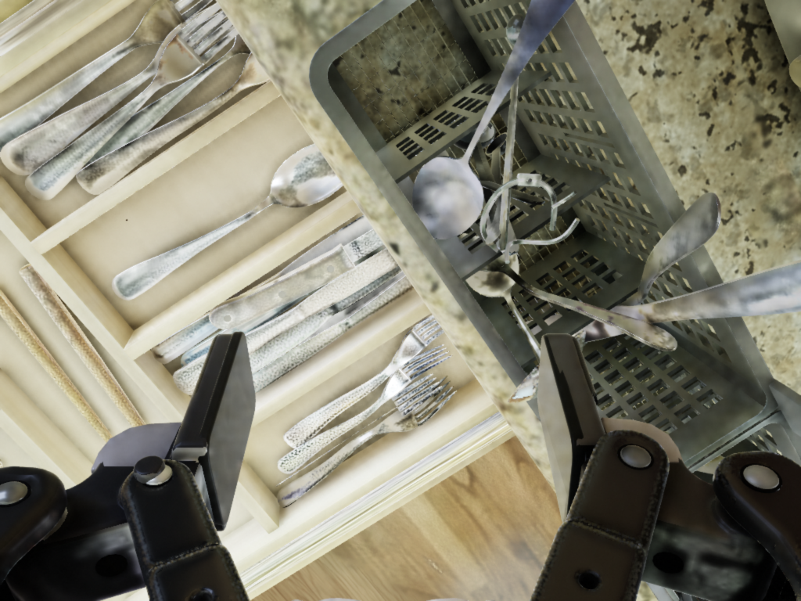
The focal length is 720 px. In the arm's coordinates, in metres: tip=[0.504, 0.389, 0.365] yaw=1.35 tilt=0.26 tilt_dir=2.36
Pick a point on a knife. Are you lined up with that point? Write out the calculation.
Knife: at (328, 270)
Spot straight below the gripper: (328, 155)
Gap right in the image ≈ -0.003 m
Gap up in the image ≈ -0.081 m
Image right, in the arm's axes = (cos(yaw), sin(yaw)) = (cos(1.35), sin(1.35)) = (0.219, 0.976)
Image up, in the arm's axes = (-sin(yaw), cos(yaw)) = (-0.976, 0.219)
Move = gap right · image right + gap up · image up = -0.003 · (0.219, 0.976) + (-0.081) · (-0.976, 0.219) = (0.078, -0.021) m
Goal = tip + move = (0.504, 0.389) + (0.078, -0.021) = (0.582, 0.368) m
Length of the move = √(0.078² + (-0.021)²) = 0.081 m
Lined up (within 0.02 m)? 0.081 ≥ 0.02, so no
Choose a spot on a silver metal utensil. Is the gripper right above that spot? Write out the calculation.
Silver metal utensil: at (507, 240)
Spot straight below the gripper: (328, 155)
Gap right in the image ≈ 0.070 m
Gap up in the image ≈ -0.011 m
Image right, in the arm's axes = (cos(yaw), sin(yaw)) = (cos(1.35), sin(1.35)) = (0.219, 0.976)
Image up, in the arm's axes = (-sin(yaw), cos(yaw)) = (-0.976, 0.219)
Move = gap right · image right + gap up · image up = 0.070 · (0.219, 0.976) + (-0.011) · (-0.976, 0.219) = (0.026, 0.066) m
Goal = tip + move = (0.504, 0.389) + (0.026, 0.066) = (0.530, 0.455) m
Length of the move = √(0.026² + 0.066²) = 0.071 m
Lined up (within 0.02 m)? 0.071 ≥ 0.02, so no
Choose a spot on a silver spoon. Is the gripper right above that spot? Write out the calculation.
Silver spoon: at (450, 182)
Spot straight below the gripper: (328, 155)
Gap right in the image ≈ 0.056 m
Gap up in the image ≈ 0.006 m, ignoring height (the point only appears below the landing spot because of the viewpoint)
Image right, in the arm's axes = (cos(yaw), sin(yaw)) = (cos(1.35), sin(1.35)) = (0.219, 0.976)
Image up, in the arm's axes = (-sin(yaw), cos(yaw)) = (-0.976, 0.219)
Move = gap right · image right + gap up · image up = 0.056 · (0.219, 0.976) + 0.006 · (-0.976, 0.219) = (0.006, 0.056) m
Goal = tip + move = (0.504, 0.389) + (0.006, 0.056) = (0.510, 0.445) m
Length of the move = √(0.006² + 0.056²) = 0.056 m
Lined up (within 0.02 m)? 0.056 ≥ 0.02, so no
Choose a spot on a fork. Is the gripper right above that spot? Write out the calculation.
Fork: at (77, 155)
Spot straight below the gripper: (328, 155)
Gap right in the image ≈ -0.169 m
Gap up in the image ≈ 0.005 m
Image right, in the arm's axes = (cos(yaw), sin(yaw)) = (cos(1.35), sin(1.35)) = (0.219, 0.976)
Image up, in the arm's axes = (-sin(yaw), cos(yaw)) = (-0.976, 0.219)
Move = gap right · image right + gap up · image up = -0.169 · (0.219, 0.976) + 0.005 · (-0.976, 0.219) = (-0.042, -0.164) m
Goal = tip + move = (0.504, 0.389) + (-0.042, -0.164) = (0.462, 0.225) m
Length of the move = √((-0.042)² + (-0.164)²) = 0.169 m
Lined up (within 0.02 m)? 0.169 ≥ 0.02, so no
